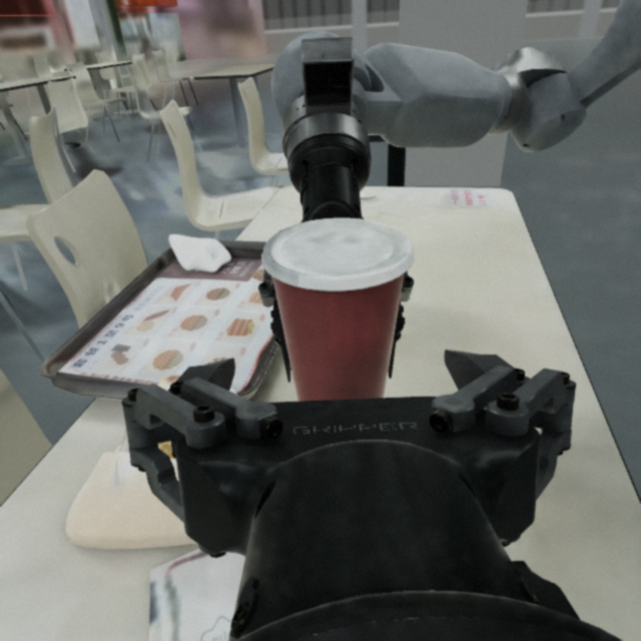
Measured from the camera, the white napkin @ [183, 245] is 0.845 meters away.
Between the brown food tray @ [59, 382] and the chair @ [212, 218], the nearer to the camera turns out to be the brown food tray.
In this image, the depth of the red white paper @ [474, 194] is roughly 1.131 meters.
The depth at the spot at pixel [291, 57] is 0.420 meters.
The distance from the camera to the spot at pixel [581, 543] is 0.393 meters.
